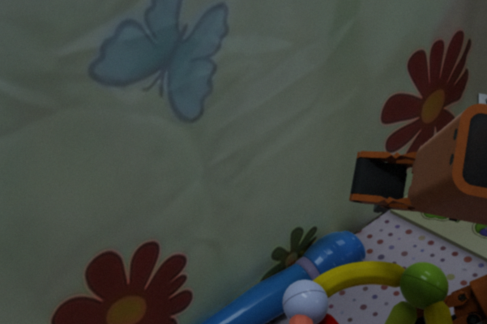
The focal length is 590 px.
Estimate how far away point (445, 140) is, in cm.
27.1
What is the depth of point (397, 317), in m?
0.451
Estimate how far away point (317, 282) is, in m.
0.461
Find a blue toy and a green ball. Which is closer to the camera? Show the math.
Blue toy: at (254, 314), depth ≈ 62.4 cm
Green ball: at (431, 286), depth ≈ 43.1 cm
Compare the depths: 43.1 < 62.4
Closer: green ball
